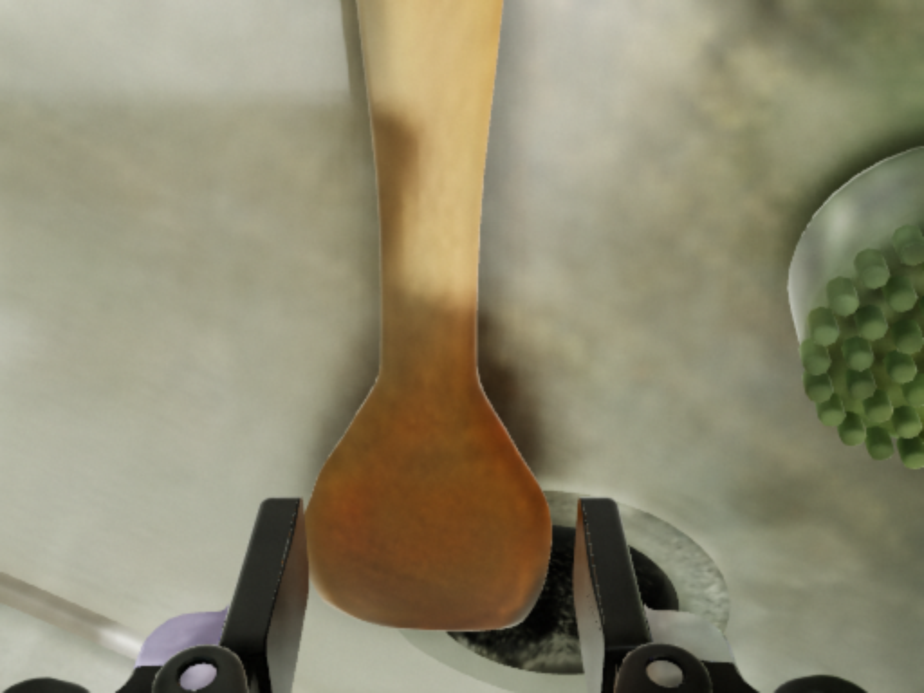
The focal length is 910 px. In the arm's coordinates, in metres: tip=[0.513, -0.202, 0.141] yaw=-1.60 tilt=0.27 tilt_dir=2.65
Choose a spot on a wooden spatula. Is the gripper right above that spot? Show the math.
Wooden spatula: pixel (399, 529)
Where the gripper would land: (474, 337)
Gap right in the image ~ -0.021 m
Gap up in the image ~ -0.077 m
Image right, in the arm's axes = (cos(yaw), sin(yaw)) = (cos(-1.60), sin(-1.60)) = (-0.029, -1.000)
Image up, in the arm's axes = (-sin(yaw), cos(yaw)) = (1.000, -0.029)
Move = gap right * image right + gap up * image up = -0.021 * (-0.029, -1.000) + (-0.077) * (1.000, -0.029) = (-0.076, 0.023) m
New position = tip + move = (0.513, -0.202) + (-0.076, 0.023) = (0.437, -0.179) m
Distance to move = sqrt((-0.076)**2 + 0.023**2) = 0.079 m
Lined up (within 0.02 m)? 0.079 >= 0.02, so no
